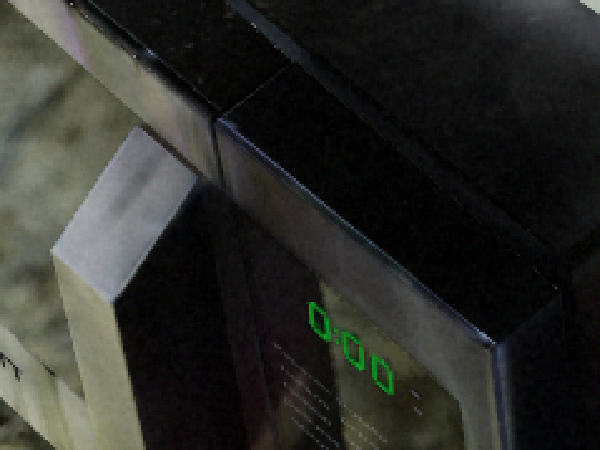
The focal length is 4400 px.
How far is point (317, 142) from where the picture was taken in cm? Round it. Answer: 104 cm
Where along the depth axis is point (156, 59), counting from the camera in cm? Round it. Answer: 106 cm
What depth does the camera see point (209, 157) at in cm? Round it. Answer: 106 cm
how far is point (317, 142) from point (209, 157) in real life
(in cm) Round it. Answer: 3 cm
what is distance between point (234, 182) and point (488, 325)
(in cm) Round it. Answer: 8 cm
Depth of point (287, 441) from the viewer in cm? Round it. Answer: 115 cm
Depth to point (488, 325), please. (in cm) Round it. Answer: 101 cm
